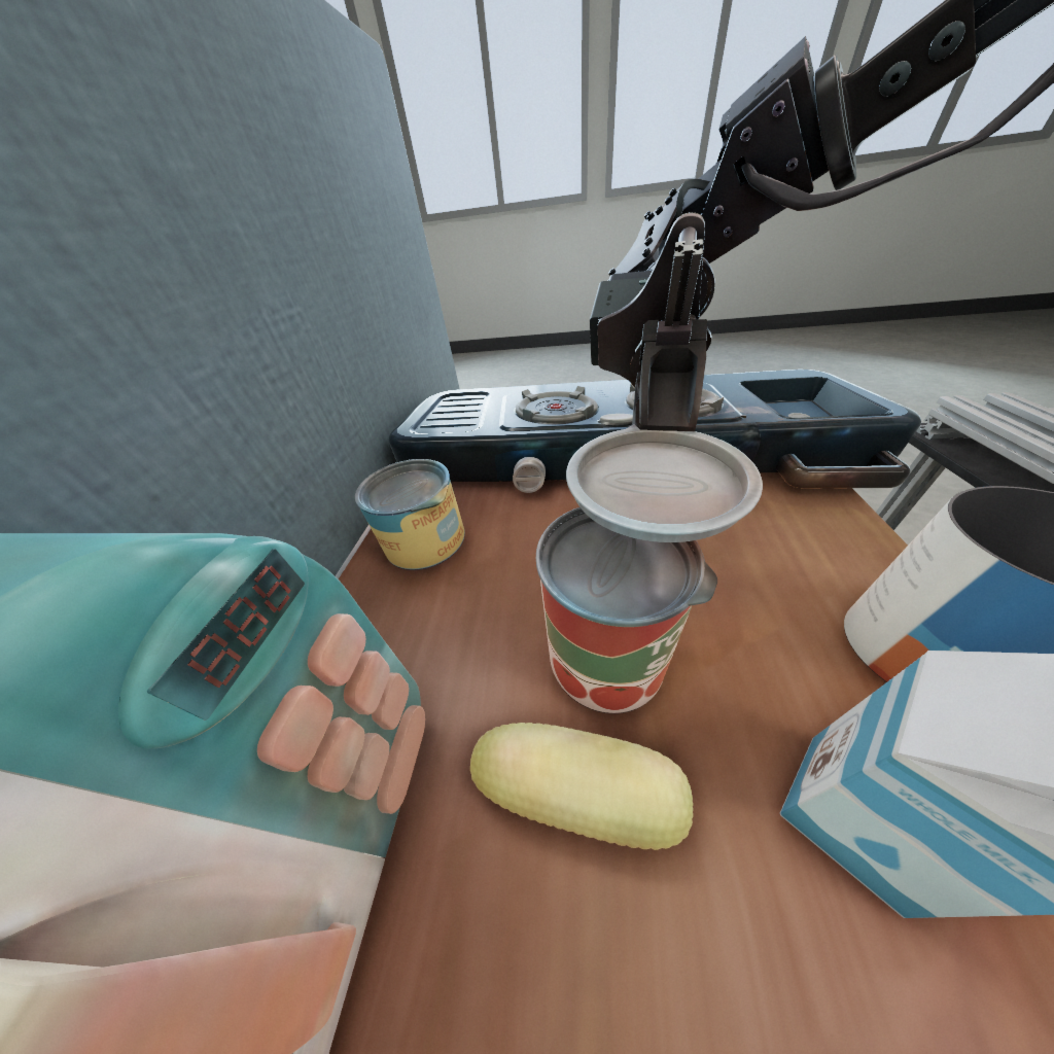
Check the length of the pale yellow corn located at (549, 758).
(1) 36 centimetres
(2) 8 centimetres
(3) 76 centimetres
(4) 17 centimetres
2

